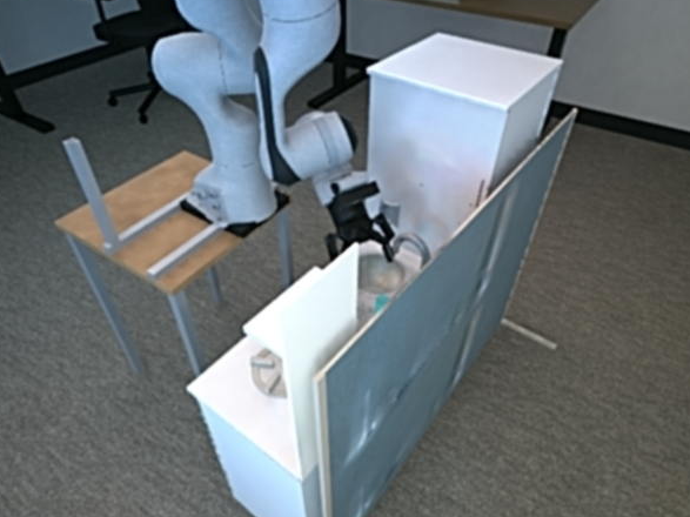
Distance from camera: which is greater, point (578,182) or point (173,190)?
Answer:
Point (578,182).
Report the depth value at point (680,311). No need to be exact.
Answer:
1.7 m.
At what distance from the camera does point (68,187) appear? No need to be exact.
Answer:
2.3 m.
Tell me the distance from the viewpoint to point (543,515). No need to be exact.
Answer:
1.2 m.
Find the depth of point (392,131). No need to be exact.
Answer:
1.0 m.
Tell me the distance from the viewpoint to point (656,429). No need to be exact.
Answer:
1.4 m.
